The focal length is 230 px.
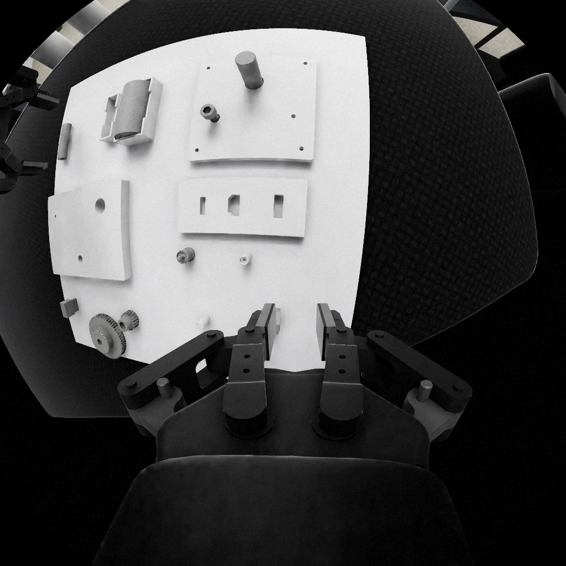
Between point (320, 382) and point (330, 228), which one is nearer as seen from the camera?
point (320, 382)

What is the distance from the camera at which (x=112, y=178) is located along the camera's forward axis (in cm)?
18.7

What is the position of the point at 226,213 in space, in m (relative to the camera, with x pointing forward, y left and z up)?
(0.187, 0.048, 0.058)

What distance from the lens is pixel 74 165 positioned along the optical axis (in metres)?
0.182

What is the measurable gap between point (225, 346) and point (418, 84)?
11.38 inches

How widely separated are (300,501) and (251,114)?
0.221 metres

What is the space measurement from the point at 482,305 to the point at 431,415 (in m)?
0.245

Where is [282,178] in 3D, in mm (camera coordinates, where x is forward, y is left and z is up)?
(177, 1, 84)

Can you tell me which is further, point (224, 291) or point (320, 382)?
point (224, 291)

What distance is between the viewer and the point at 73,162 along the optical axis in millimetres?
180

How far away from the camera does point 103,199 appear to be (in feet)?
0.594

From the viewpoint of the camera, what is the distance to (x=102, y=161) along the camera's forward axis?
0.182 metres

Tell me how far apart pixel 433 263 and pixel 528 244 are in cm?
17.7

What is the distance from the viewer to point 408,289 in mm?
212

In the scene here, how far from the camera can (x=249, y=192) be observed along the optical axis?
7.13 inches

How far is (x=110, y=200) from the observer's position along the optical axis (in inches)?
7.13

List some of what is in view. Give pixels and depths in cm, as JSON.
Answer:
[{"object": "thick grey cylinder", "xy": [136, 110], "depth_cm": 14.3}, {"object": "thin grey cylinder", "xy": [62, 155], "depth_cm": 16.7}, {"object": "grey peg", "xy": [247, 64], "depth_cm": 11.5}]
